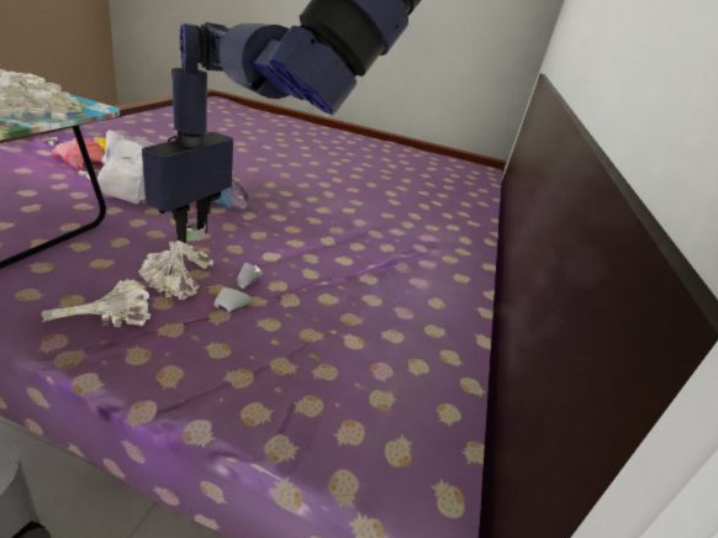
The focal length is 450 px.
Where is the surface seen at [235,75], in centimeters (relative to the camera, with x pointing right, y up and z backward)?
(-12.6, 19.6, -44.7)

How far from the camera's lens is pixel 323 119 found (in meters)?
2.25

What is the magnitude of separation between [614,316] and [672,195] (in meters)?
0.13

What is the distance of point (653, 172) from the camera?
49.4 centimetres

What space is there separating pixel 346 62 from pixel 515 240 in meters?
0.95

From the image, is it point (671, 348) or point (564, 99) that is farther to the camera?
point (564, 99)

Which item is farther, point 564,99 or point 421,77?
point 421,77

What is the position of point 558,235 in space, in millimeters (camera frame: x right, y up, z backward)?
(323, 56, -741)

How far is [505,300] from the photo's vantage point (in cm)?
105.4

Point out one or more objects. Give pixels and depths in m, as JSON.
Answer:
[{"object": "paper wrapper", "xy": [232, 301], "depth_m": 0.887}]

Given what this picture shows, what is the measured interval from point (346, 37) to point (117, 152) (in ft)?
3.80

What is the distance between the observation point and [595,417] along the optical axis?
0.41 meters

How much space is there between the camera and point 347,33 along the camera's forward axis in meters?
0.32

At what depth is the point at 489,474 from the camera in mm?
713

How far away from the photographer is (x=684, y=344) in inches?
12.08

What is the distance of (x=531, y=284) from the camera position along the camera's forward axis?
830 mm

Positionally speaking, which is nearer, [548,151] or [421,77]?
[548,151]

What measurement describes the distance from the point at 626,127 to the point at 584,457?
45.9 centimetres
